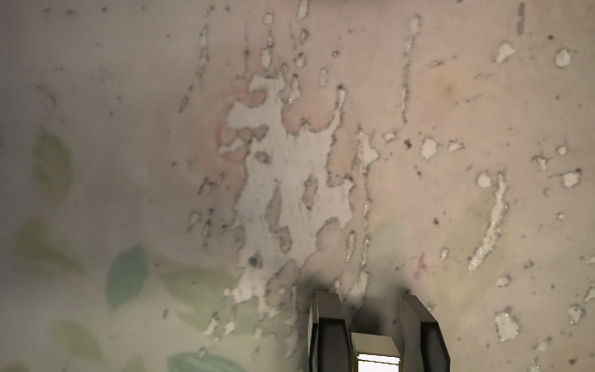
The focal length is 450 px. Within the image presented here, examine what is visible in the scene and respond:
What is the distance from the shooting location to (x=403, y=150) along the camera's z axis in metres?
0.179

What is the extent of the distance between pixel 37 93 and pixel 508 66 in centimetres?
18.7

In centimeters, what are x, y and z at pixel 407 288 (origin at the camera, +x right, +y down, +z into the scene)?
(4.4, 4.1, 18.2)

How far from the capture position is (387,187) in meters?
0.180

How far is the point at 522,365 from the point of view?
0.183 metres

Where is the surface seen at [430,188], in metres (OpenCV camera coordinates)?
(0.053, 0.001, 0.179)

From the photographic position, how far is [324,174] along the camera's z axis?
0.180 metres

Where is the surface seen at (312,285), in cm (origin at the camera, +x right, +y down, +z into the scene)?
(0.6, 4.0, 18.2)

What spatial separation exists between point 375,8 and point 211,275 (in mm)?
124

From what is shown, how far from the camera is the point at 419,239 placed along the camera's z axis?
0.181m

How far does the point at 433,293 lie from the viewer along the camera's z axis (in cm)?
18.2

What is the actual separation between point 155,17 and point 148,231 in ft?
0.280

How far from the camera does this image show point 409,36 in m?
0.176

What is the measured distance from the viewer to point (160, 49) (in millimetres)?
178

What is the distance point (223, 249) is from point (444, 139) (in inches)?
3.88

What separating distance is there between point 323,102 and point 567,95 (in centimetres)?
9.7

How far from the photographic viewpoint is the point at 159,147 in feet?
0.590

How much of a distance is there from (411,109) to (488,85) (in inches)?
1.26
